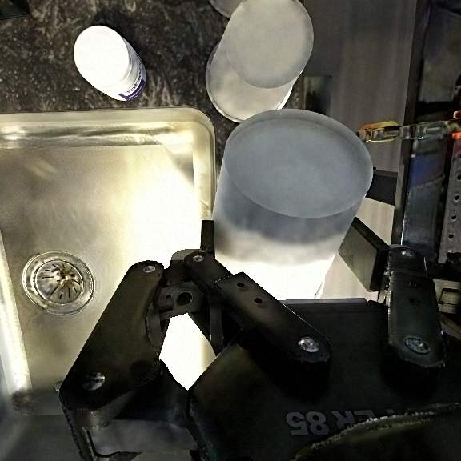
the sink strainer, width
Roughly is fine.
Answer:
~0.08 m
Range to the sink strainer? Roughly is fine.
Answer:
~0.55 m
